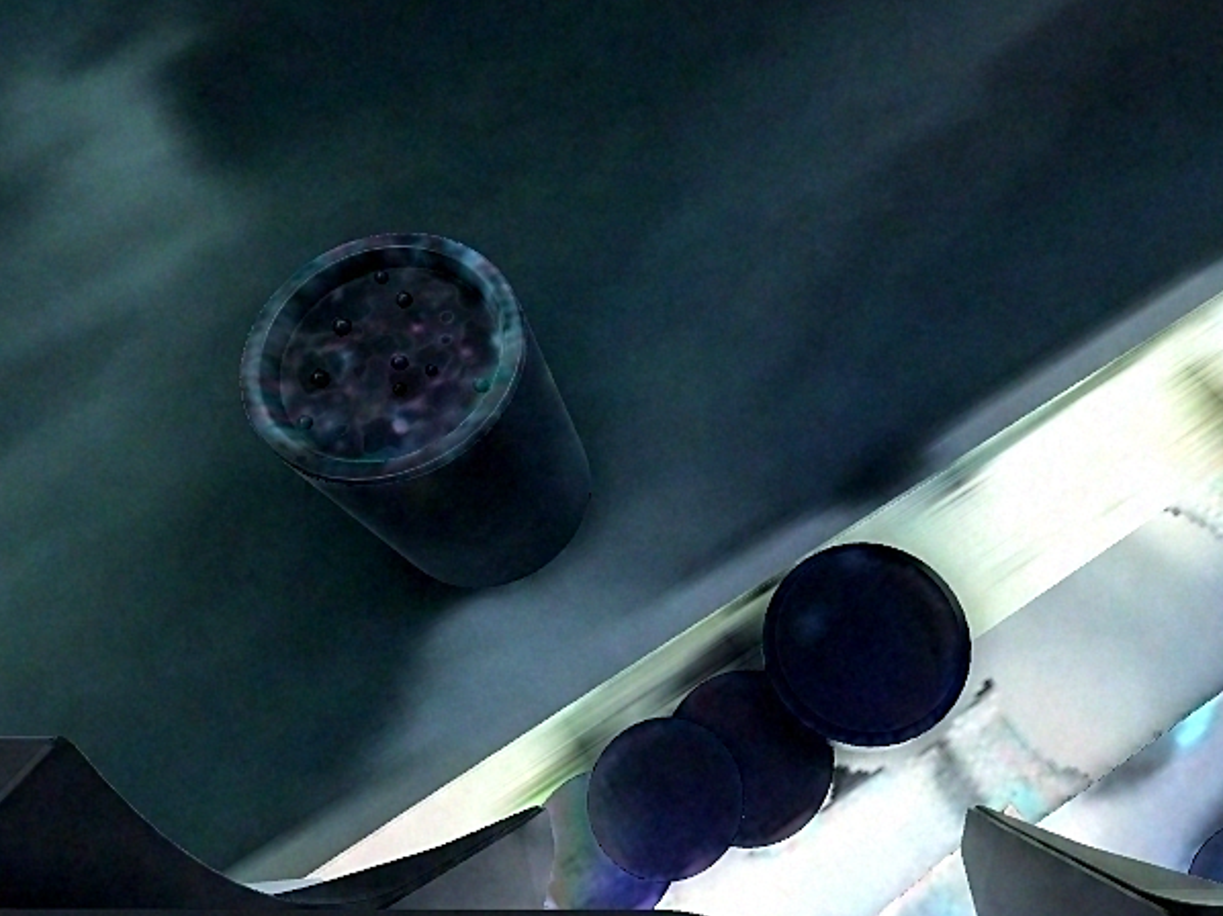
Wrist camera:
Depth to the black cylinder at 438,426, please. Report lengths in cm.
21.9 centimeters

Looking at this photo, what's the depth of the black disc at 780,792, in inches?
9.7 inches

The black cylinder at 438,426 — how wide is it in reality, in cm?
7.0 centimeters

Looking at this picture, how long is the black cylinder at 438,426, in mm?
110 millimeters

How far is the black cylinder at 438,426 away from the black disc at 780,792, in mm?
135 millimeters

